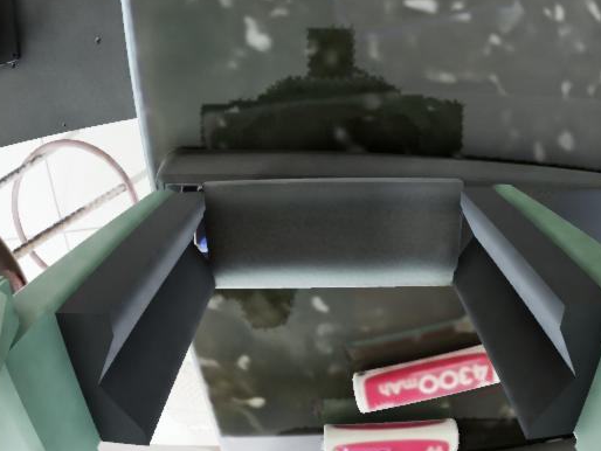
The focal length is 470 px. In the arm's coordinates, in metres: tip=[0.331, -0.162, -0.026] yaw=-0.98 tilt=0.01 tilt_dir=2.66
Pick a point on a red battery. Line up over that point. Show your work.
Red battery: pixel (451, 369)
Where the gripper would land: (332, 198)
Gap right in the image ≈ 0.038 m
Gap up in the image ≈ -0.058 m
Image right, in the arm's axes = (cos(yaw), sin(yaw)) = (cos(-0.98), sin(-0.98)) = (0.557, -0.830)
Image up, in the arm's axes = (-sin(yaw), cos(yaw)) = (0.830, 0.557)
Move = gap right × image right + gap up × image up = 0.038 × (0.557, -0.830) + (-0.058) × (0.830, 0.557) = (-0.027, -0.064) m
New position = tip + move = (0.331, -0.162) + (-0.027, -0.064) = (0.304, -0.226) m
Distance to move = √((-0.027)² + (-0.064)²) = 0.069 m
Lined up already (within 0.02 m)? 0.069 ≥ 0.02, so no
